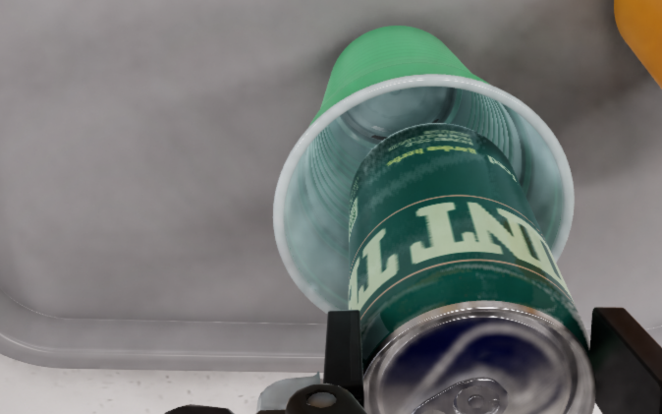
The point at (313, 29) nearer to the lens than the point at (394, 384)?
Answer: no
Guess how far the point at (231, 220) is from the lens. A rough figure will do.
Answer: about 14 in
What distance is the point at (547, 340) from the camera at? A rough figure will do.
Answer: about 6 in
